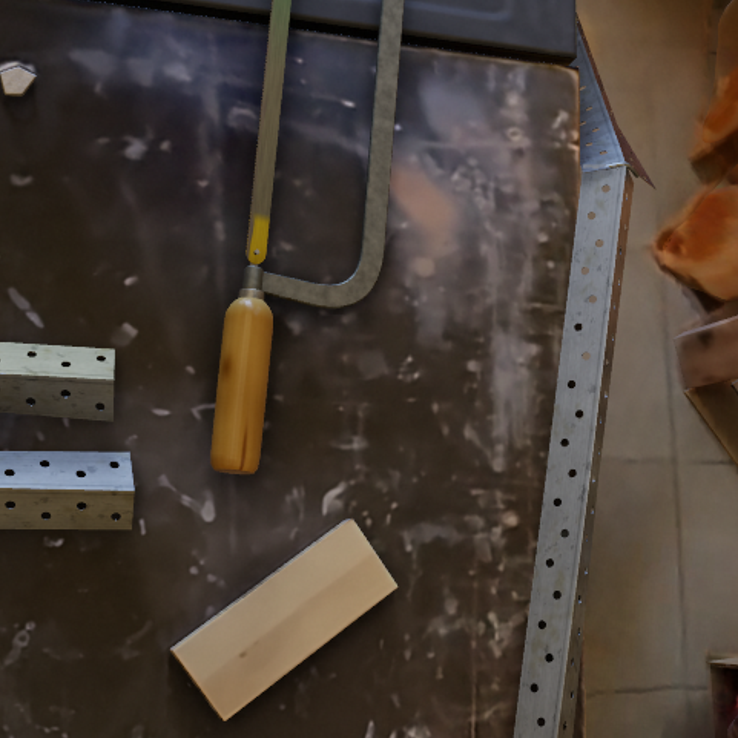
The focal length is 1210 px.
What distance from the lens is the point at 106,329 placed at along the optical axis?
749 millimetres

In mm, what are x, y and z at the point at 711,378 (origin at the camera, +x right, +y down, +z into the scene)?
(497, 14, 1753)

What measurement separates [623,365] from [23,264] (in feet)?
3.909

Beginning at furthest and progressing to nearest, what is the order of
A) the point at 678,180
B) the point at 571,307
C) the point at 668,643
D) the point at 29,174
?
1. the point at 678,180
2. the point at 668,643
3. the point at 571,307
4. the point at 29,174

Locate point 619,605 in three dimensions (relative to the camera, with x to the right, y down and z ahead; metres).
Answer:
(0.357, 0.337, 1.712)

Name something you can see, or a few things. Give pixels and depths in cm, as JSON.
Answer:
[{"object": "grey hacksaw", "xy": [233, 387], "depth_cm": 73.2}, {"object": "metal angle bracket", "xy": [28, 497], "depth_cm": 70.4}, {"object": "perforated metal angle strip", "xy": [586, 448], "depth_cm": 79.4}, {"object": "pale wood block", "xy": [342, 557], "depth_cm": 74.4}]

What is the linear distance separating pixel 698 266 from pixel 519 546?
3.570 ft

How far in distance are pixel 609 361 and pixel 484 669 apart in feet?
0.739

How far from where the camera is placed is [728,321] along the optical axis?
171.2 cm

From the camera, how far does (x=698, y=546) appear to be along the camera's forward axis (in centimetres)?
175.9

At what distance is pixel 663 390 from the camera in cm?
178.9

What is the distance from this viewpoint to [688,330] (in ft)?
5.960

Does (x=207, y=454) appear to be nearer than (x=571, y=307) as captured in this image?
Yes

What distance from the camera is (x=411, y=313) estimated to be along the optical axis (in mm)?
800

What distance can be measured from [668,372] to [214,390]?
46.09 inches

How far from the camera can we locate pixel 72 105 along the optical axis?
76.9 centimetres

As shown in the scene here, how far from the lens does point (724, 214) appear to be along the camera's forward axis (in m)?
1.783

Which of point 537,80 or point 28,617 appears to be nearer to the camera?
point 28,617
